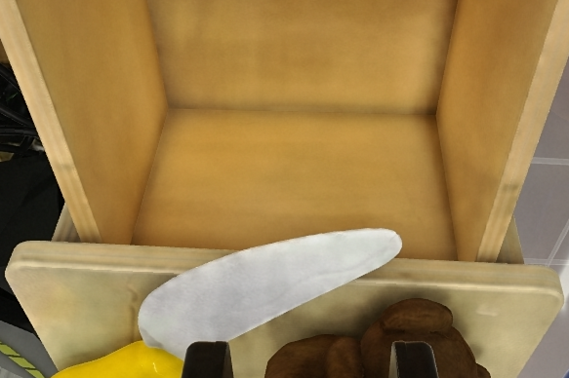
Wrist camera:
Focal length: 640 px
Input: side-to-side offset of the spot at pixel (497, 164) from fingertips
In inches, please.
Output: Right 1.8 inches
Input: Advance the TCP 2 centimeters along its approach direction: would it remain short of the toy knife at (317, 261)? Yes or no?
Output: Yes
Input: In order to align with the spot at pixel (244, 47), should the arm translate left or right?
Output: Left
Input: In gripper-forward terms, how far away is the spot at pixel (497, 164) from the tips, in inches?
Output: About 2.0 inches
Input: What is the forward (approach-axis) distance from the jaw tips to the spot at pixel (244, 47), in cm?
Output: About 13.5 centimeters
